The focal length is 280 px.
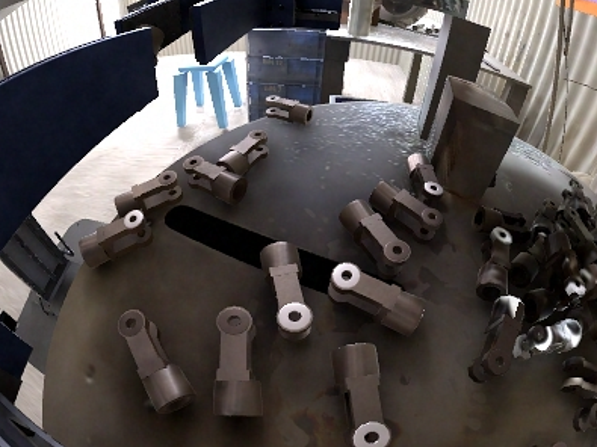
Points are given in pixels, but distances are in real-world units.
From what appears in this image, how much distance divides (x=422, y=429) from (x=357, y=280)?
0.182ft

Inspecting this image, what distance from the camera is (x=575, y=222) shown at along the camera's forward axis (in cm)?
8.6

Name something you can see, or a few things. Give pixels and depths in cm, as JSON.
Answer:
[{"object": "metal fitting", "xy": [245, 160], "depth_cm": 13.1}]

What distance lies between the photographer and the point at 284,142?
0.159 metres

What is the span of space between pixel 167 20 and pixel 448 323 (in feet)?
0.637

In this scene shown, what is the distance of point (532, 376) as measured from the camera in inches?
2.68

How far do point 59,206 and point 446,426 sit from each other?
194.7 centimetres

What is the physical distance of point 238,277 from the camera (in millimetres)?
101

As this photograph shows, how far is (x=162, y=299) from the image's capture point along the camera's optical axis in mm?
93

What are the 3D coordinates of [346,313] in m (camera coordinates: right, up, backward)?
(0.016, -0.032, -0.093)

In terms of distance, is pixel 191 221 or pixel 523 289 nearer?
pixel 523 289

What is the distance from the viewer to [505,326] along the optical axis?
2.84 inches

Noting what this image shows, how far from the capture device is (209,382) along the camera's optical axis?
0.075 meters

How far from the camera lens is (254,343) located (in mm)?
85

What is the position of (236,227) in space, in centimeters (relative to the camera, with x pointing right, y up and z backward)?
(-2.7, -0.2, -11.8)

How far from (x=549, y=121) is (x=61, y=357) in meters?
0.456

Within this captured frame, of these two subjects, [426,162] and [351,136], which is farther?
[351,136]

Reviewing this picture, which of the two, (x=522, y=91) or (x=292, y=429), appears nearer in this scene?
(x=292, y=429)
